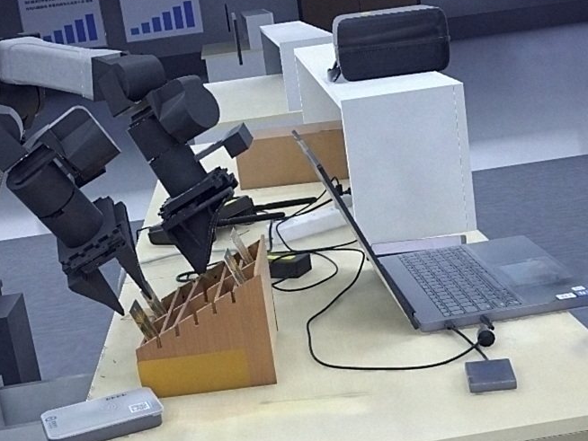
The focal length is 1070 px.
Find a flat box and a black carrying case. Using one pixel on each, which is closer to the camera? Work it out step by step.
Flat box: pixel (127, 418), depth: about 114.9 cm
Black carrying case: pixel (424, 30), depth: about 197.9 cm
Comparison: 114.9 < 197.9
Closer to the camera: flat box
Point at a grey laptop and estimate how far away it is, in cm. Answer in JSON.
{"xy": [477, 272], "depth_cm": 152.0}
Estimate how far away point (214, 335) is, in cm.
122.4
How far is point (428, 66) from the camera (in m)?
2.00
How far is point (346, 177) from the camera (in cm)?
243.5
